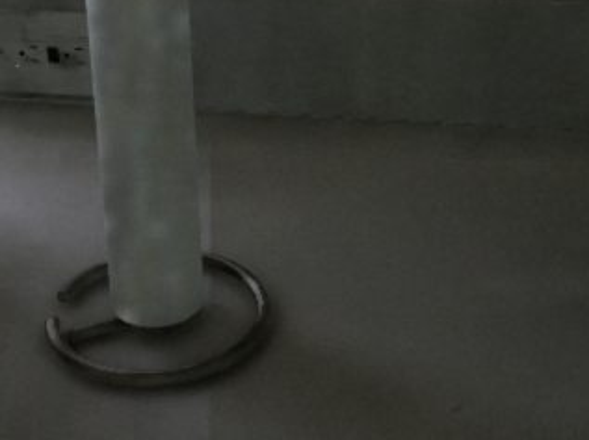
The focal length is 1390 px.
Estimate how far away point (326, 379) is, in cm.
81.1
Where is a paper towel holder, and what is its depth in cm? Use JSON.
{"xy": [253, 340], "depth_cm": 83.6}
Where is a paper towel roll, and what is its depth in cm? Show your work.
Position in the image: (147, 288)
Edges: (93, 93), (192, 86)
Span in the image = sqrt((192 - 93)**2 + (93 - 86)**2) = 99 px
Actual span ~ 5.8 cm
Distance = focal length * actual span / span in the image = 1390 * 5.8 / 99 = 81.4 cm
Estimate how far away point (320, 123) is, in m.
1.111
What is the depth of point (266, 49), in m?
1.108
